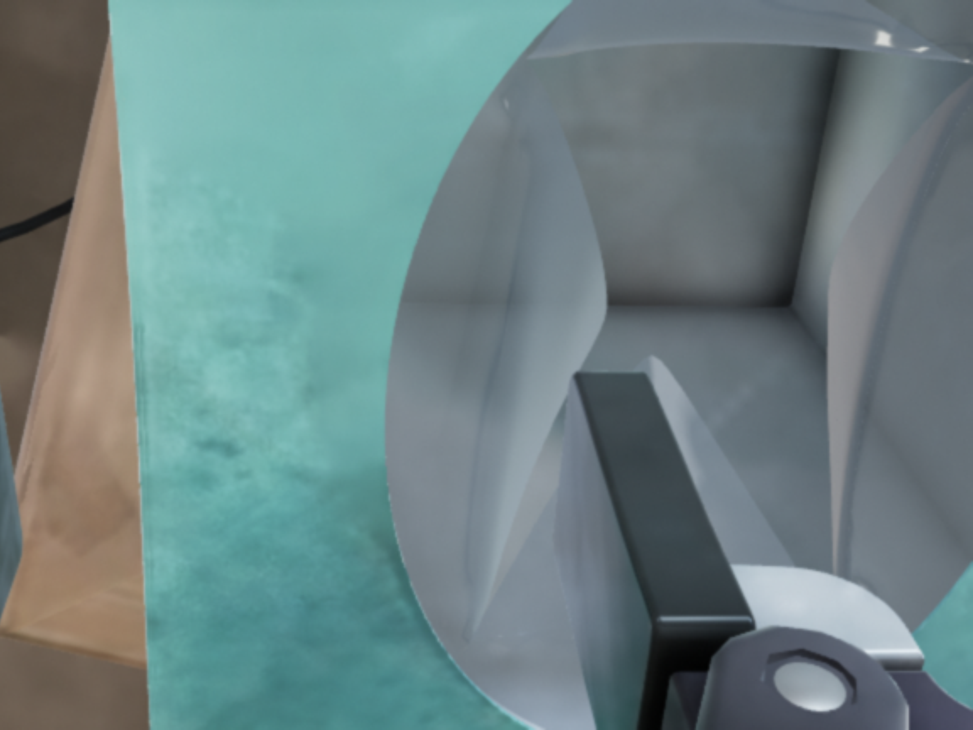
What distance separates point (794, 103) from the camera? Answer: 240 mm
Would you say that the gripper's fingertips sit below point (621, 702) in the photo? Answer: no
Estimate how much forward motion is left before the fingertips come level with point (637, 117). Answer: 127 mm
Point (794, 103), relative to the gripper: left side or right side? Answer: right
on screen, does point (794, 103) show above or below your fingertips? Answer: above
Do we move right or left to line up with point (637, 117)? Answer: right
